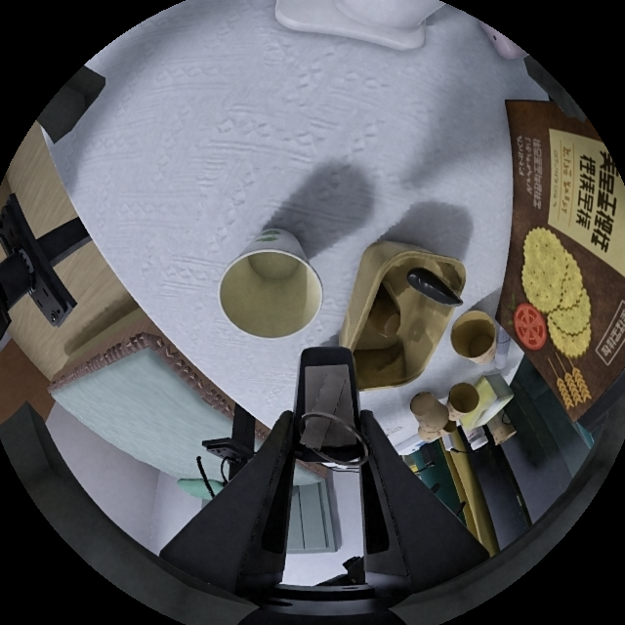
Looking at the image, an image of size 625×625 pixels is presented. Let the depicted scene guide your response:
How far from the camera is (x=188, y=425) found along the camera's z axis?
946 millimetres

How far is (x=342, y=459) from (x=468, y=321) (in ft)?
1.06

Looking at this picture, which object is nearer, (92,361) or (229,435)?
(92,361)

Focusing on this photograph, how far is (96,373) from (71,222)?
0.89m

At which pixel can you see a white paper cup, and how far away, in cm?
(274,270), 22.0 cm

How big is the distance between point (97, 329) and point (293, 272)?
1695 mm

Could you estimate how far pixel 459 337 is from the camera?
0.31 m

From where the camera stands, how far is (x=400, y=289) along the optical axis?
0.25m

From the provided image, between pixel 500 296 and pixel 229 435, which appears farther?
pixel 229 435

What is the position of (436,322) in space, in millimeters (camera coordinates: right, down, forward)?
(133, 11, 227)

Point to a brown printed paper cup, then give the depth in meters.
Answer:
(478, 337), 0.321 meters

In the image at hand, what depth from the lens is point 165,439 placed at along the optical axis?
1074mm

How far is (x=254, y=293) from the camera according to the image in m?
0.20

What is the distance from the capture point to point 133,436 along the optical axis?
105.8 cm

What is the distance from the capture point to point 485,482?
0.85m

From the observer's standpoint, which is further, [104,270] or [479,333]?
[104,270]

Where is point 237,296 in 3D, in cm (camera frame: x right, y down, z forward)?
(-5.9, -1.3, 17.7)

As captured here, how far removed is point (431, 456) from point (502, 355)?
359 mm

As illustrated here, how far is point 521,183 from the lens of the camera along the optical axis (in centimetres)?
16.3
